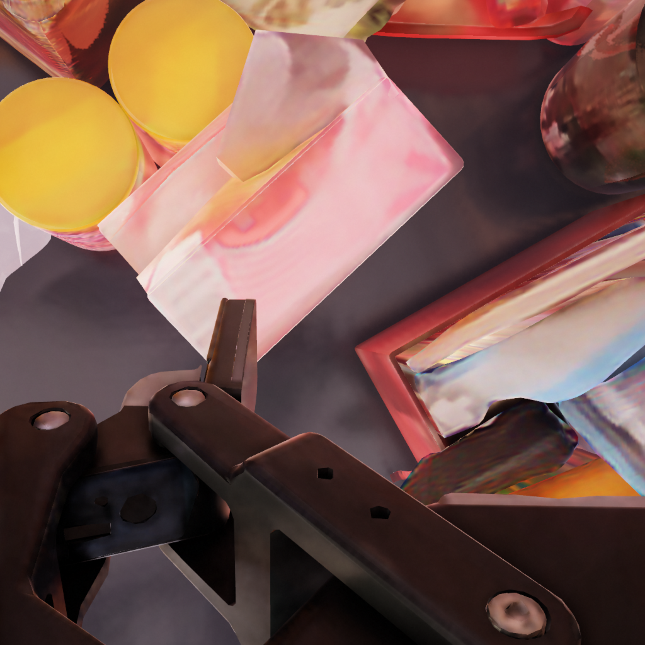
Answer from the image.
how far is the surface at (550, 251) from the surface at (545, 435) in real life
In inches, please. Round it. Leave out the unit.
4
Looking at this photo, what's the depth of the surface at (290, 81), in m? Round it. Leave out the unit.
0.25
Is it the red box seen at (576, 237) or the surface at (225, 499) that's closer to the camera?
surface at (225, 499)
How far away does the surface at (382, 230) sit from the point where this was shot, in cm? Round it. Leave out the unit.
24
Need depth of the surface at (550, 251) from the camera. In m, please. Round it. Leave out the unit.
0.38
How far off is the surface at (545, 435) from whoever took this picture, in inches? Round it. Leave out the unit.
13
